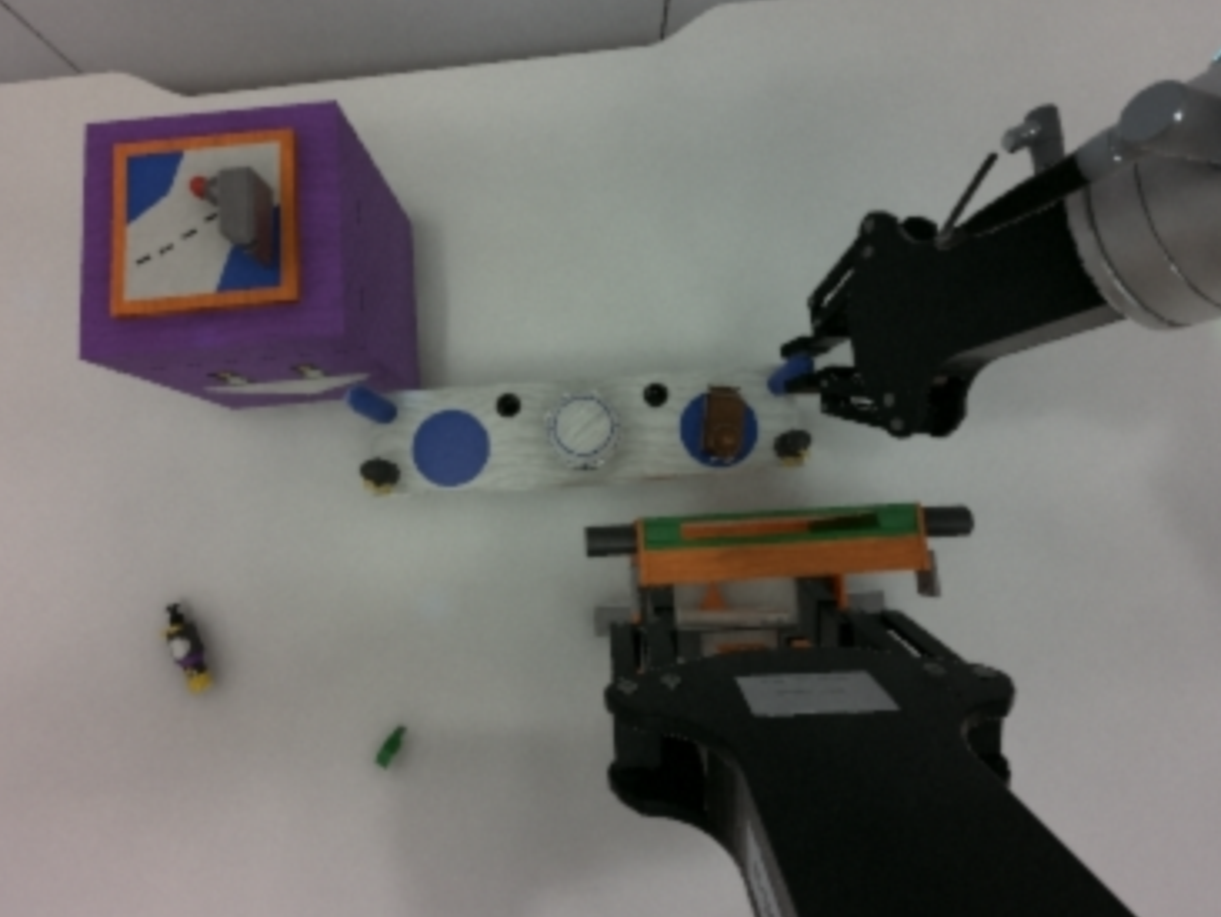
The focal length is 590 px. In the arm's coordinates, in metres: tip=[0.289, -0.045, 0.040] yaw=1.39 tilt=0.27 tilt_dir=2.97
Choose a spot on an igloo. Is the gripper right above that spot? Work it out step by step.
Igloo: at (582, 435)
Where the gripper would land: (682, 578)
Offset right in the picture: about -0.050 m
Offset up in the picture: about 0.075 m
Picture right, in the arm's axes = (cos(yaw), sin(yaw)) = (cos(1.39), sin(1.39)) = (0.180, 0.984)
Picture up, in the arm's axes = (-sin(yaw), cos(yaw)) = (-0.984, 0.180)
Move = offset right * picture right + offset up * picture up = -0.050 * (0.180, 0.984) + 0.075 * (-0.984, 0.180) = (-0.083, -0.036) m
Goal = tip + move = (0.289, -0.045) + (-0.083, -0.036) = (0.206, -0.081) m
Length of the move = sqrt((-0.083)^2 + (-0.036)^2) = 0.090 m
Lined up (within 0.02 m)? 0.090 >= 0.02, so no
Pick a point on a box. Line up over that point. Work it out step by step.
Box: at (365, 311)
Where the gripper would land: (682, 578)
Offset right in the picture: about -0.151 m
Offset up in the picture: about 0.138 m
Picture right, in the arm's axes = (cos(yaw), sin(yaw)) = (cos(1.39), sin(1.39)) = (0.180, 0.984)
Picture up, in the arm's axes = (-sin(yaw), cos(yaw)) = (-0.984, 0.180)
Move = offset right * picture right + offset up * picture up = -0.151 * (0.180, 0.984) + 0.138 * (-0.984, 0.180) = (-0.163, -0.124) m
Goal = tip + move = (0.289, -0.045) + (-0.163, -0.124) = (0.126, -0.169) m
Length of the move = sqrt((-0.163)^2 + (-0.124)^2) = 0.205 m
Lined up to begin with (within 0.02 m)? 0.205 >= 0.02, so no
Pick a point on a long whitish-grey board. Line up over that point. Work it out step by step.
Long whitish-grey board: at (455, 455)
Where the gripper would land: (682, 578)
Offset right in the picture: about -0.120 m
Offset up in the picture: about 0.073 m
Picture right, in the arm's axes = (cos(yaw), sin(yaw)) = (cos(1.39), sin(1.39)) = (0.180, 0.984)
Picture up, in the arm's axes = (-sin(yaw), cos(yaw)) = (-0.984, 0.180)
Move = offset right * picture right + offset up * picture up = -0.120 * (0.180, 0.984) + 0.073 * (-0.984, 0.180) = (-0.093, -0.105) m
Goal = tip + move = (0.289, -0.045) + (-0.093, -0.105) = (0.196, -0.150) m
Length of the move = sqrt((-0.093)^2 + (-0.105)^2) = 0.140 m
Lined up to begin with (within 0.02 m)? 0.140 >= 0.02, so no
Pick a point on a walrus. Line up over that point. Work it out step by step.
Walrus: at (715, 415)
Where the gripper would land: (682, 578)
Offset right in the picture: about 0.017 m
Offset up in the picture: about 0.084 m
Picture right, in the arm's axes = (cos(yaw), sin(yaw)) = (cos(1.39), sin(1.39)) = (0.180, 0.984)
Picture up, in the arm's axes = (-sin(yaw), cos(yaw)) = (-0.984, 0.180)
Move = offset right * picture right + offset up * picture up = 0.017 * (0.180, 0.984) + 0.084 * (-0.984, 0.180) = (-0.080, 0.032) m
Goal = tip + move = (0.289, -0.045) + (-0.080, 0.032) = (0.209, -0.013) m
Length of the move = sqrt((-0.080)^2 + 0.032^2) = 0.086 m
Lined up to begin with (within 0.02 m)? 0.086 >= 0.02, so no
